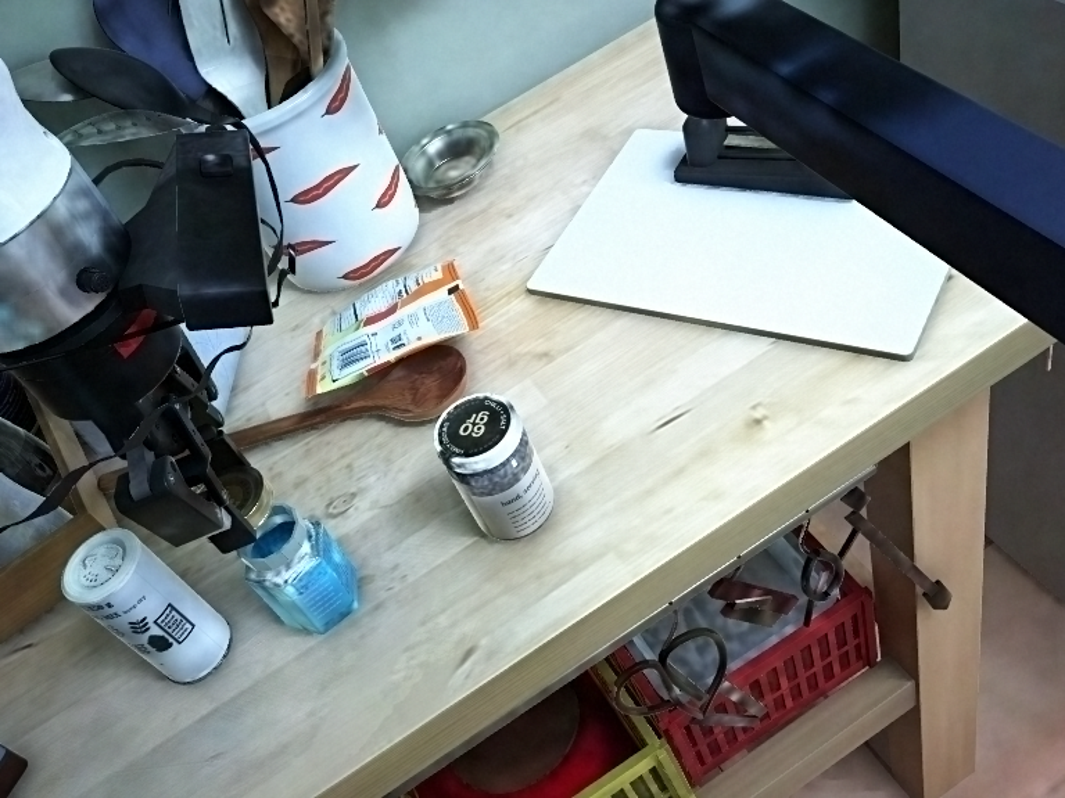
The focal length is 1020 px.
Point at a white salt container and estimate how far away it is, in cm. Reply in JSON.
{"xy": [136, 578], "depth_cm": 59.1}
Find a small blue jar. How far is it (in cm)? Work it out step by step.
Location: (297, 559)
Edges: (266, 602), (332, 539)
Span in the image = sqrt((332 - 266)^2 + (602 - 539)^2) = 91 px
True span: about 5.7 cm
Distance = focal length * true span / span in the image = 1020 * 5.7 / 91 = 63.9 cm
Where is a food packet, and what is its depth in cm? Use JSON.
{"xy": [388, 335], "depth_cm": 76.3}
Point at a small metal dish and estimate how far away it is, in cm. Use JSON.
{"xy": [434, 168], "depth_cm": 94.8}
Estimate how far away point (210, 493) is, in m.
0.53
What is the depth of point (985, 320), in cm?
65.6
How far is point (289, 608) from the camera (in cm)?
63.9
